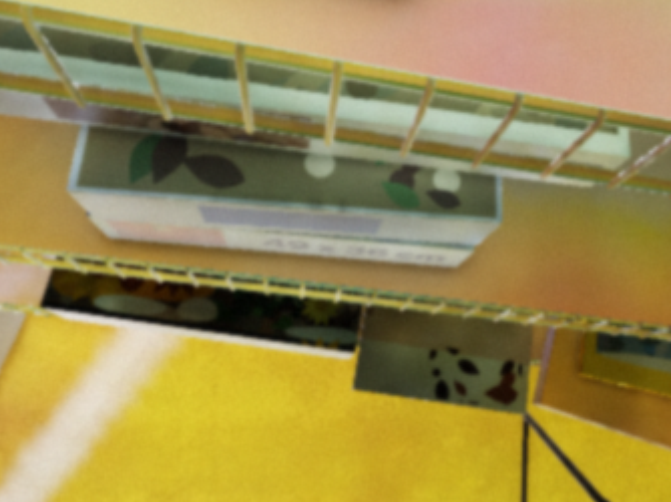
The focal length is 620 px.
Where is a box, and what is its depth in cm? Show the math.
Position in the image: (412, 197)
Endpoints: (70, 169), (502, 222)
Apparent size = √((502 - 70)² + (222 - 169)²) = 435 px
Real size ≈ 23.1 cm
Distance = focal length · real size / apparent size = 620 · 23.1 / 435 = 32.9 cm
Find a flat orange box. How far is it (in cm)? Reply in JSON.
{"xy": [647, 416], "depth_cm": 72.2}
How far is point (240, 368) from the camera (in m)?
1.277
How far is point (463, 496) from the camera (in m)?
1.286
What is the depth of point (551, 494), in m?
1.324
